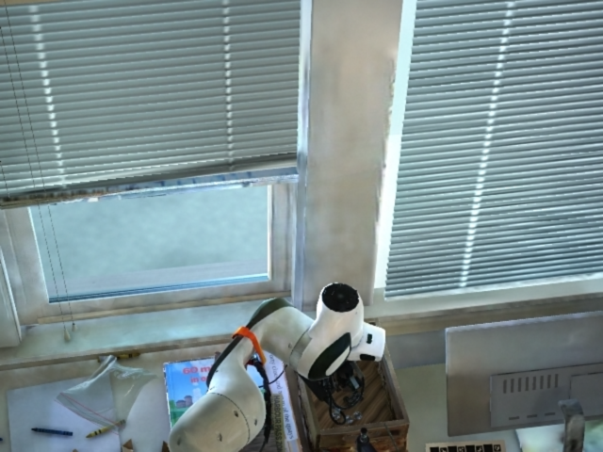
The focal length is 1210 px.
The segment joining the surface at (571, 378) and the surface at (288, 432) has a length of 61 centimeters.
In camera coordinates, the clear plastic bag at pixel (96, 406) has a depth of 247 centimeters.
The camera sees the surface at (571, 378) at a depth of 255 centimeters.
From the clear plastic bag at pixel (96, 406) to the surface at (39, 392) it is 16 centimeters.
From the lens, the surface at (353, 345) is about 228 centimeters away.
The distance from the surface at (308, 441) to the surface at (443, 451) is 36 centimeters.
